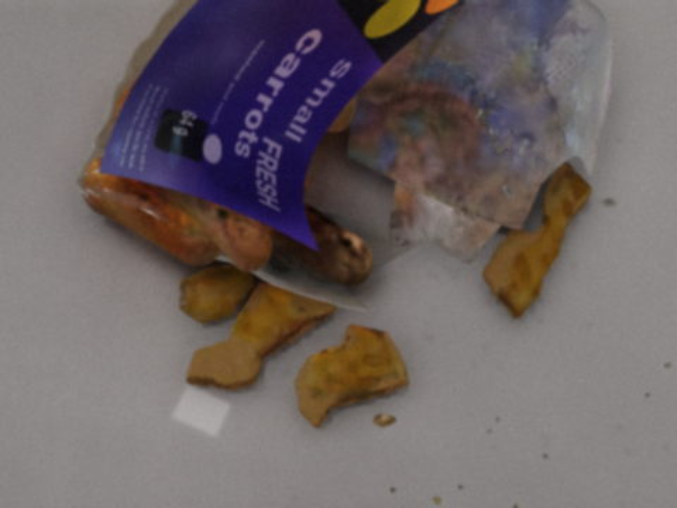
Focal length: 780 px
what is distance of the small snack bag at <435, 83> to the camera
Options: 19.6 cm | 37.0 cm

19.6 cm

how far away is the point at <600, 153> from the camera in this shot
Options: 19.6 cm | 11.5 cm | 33.3 cm | 56.6 cm

19.6 cm

For the log: distance between the point at <559, 184> and the small snack bag at <435, 83>?
Options: 6.2 cm | 4.0 cm

4.0 cm

please estimate depth for the point at <468, 411>
Options: 17.4 cm | 10.3 cm

17.4 cm

So how far is the point at <468, 411> from the point at <11, 497>?
Options: 5.3 cm | 10.1 cm

10.1 cm

So how far away from us is the point at <11, 497> in this picture?
Options: 3.6 cm | 36.0 cm | 7.7 cm | 16.7 cm

16.7 cm

At what distance from the camera does the point at <494, 425> appear?
Options: 17.3 cm | 6.1 cm | 10.3 cm

17.3 cm

What's the depth of the point at <508, 305> in this frame?
Options: 48.4 cm | 29.4 cm | 79.5 cm | 17.9 cm

17.9 cm

